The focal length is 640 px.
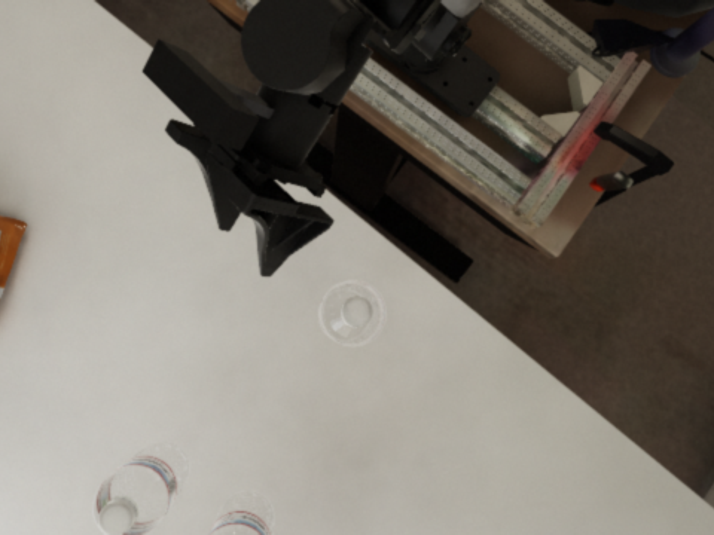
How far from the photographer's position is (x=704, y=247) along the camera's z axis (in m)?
1.593

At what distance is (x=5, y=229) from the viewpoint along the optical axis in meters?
0.730

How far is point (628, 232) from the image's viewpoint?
1.580 meters

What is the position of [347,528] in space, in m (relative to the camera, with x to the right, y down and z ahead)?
(-0.011, 0.302, 0.739)

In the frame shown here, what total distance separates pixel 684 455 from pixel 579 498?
37.69 inches

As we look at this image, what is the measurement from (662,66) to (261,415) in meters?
0.664

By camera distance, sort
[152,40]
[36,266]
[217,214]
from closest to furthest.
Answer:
[217,214] < [36,266] < [152,40]

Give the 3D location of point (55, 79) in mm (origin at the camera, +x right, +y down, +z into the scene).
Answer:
(-355, -222, 758)

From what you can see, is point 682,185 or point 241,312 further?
point 682,185

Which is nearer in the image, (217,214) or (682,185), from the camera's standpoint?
(217,214)

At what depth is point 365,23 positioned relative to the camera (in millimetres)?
417

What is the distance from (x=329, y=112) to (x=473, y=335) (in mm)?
391

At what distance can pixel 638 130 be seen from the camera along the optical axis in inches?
33.36

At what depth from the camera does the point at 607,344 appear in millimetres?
1551

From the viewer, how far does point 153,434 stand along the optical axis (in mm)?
731

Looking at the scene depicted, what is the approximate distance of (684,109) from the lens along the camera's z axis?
1622 millimetres

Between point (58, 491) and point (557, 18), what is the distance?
0.824 m

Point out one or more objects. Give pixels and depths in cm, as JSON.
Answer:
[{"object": "water bottle", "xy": [156, 477], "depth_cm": 58.6}]
